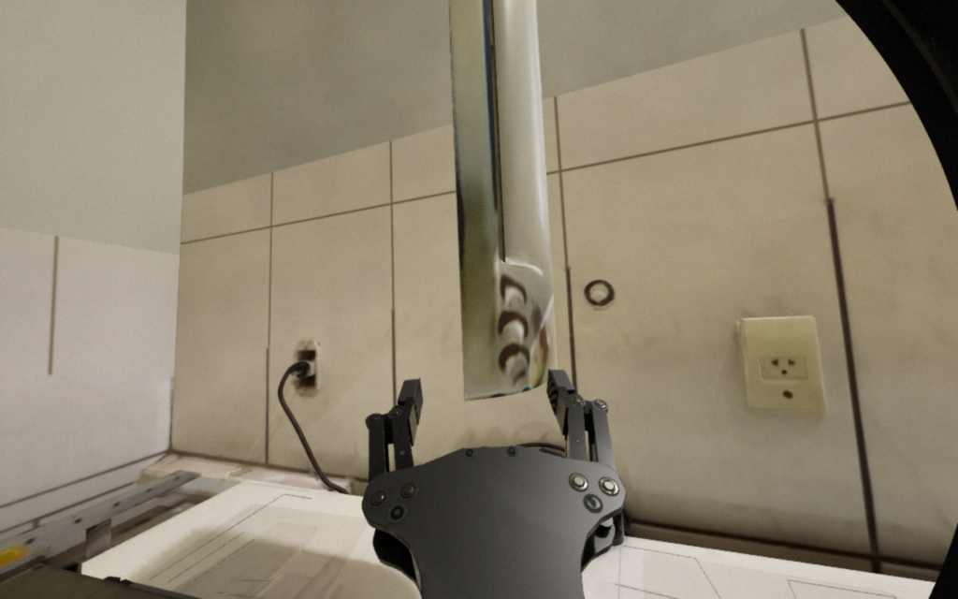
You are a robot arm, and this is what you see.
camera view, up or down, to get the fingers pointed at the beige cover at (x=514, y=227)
up

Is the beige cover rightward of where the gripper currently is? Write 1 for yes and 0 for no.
1

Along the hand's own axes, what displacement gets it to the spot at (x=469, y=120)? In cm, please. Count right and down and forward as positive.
[-0.7, -13.7, 6.6]

